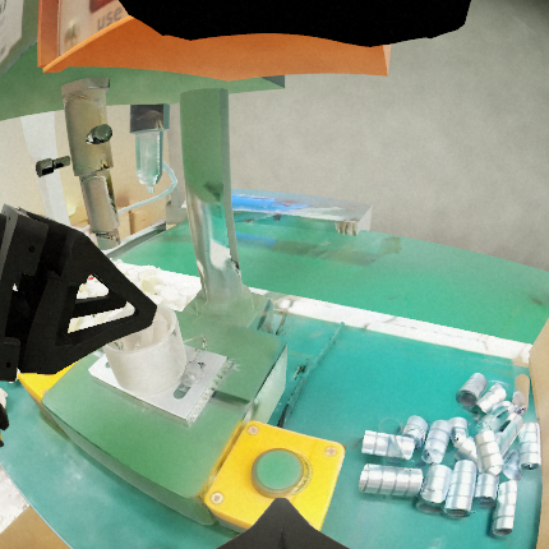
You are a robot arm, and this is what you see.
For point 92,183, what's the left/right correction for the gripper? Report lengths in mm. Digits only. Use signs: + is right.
-96
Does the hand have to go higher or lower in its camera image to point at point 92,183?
up
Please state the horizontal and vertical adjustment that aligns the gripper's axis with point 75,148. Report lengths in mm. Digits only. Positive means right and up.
(-101, 151)
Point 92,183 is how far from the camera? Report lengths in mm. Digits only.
122
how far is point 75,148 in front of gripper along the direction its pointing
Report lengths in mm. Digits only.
14
